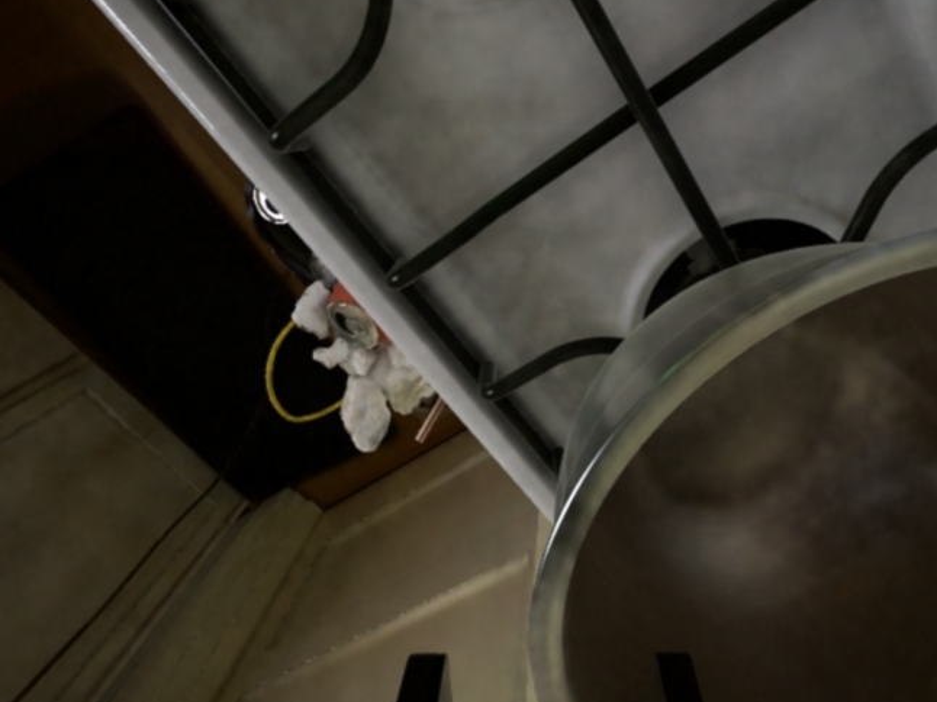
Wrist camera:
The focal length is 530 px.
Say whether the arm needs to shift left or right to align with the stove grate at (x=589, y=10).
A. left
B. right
B
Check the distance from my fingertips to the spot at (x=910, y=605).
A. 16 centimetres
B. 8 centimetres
A
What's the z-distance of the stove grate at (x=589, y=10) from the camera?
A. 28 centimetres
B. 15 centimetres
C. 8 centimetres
B
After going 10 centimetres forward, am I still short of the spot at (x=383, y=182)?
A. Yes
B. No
A
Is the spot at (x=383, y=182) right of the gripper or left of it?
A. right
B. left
B
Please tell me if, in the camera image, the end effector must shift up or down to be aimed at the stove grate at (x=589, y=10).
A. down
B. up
B
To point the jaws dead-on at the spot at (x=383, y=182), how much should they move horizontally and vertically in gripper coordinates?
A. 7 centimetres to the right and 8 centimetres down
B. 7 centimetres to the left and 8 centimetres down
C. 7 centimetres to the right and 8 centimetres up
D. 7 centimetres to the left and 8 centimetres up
D
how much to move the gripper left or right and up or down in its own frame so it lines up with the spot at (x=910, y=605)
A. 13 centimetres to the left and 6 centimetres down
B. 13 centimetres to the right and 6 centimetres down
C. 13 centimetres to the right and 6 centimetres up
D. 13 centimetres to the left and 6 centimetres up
B
